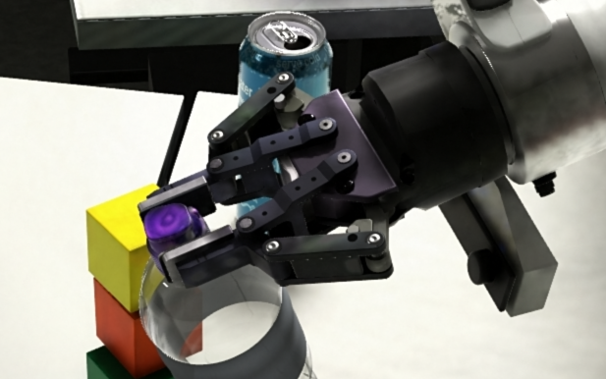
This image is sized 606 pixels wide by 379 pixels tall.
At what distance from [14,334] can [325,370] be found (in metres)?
0.21

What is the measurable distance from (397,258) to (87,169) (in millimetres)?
255

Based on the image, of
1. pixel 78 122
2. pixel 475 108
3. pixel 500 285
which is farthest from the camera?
pixel 78 122

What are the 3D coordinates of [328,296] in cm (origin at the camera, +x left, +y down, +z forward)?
(-1.8, 7.6, 121.6)

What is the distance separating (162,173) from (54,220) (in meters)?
0.10

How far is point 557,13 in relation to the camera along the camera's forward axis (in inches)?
32.28

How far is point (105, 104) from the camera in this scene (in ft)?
4.58

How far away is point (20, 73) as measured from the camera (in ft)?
9.02

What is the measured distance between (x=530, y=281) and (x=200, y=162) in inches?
20.36

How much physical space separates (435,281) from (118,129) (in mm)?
301

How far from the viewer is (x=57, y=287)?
121.3 cm

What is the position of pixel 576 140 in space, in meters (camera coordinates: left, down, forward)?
(-0.133, -0.024, 0.824)

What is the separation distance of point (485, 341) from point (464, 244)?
0.29 meters

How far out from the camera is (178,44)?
1.50 m

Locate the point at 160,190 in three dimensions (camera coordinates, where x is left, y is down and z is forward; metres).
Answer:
(0.070, 0.001, 0.843)

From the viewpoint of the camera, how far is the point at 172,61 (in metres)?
2.62

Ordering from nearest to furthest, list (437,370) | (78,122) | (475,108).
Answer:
(475,108) → (437,370) → (78,122)

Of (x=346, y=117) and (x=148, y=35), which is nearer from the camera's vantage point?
(x=346, y=117)

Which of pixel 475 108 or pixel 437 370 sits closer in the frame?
pixel 475 108

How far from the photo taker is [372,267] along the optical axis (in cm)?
80.0

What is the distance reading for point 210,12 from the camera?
1493 mm

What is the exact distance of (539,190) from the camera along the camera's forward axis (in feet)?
2.79

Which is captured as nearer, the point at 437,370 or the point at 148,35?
the point at 437,370
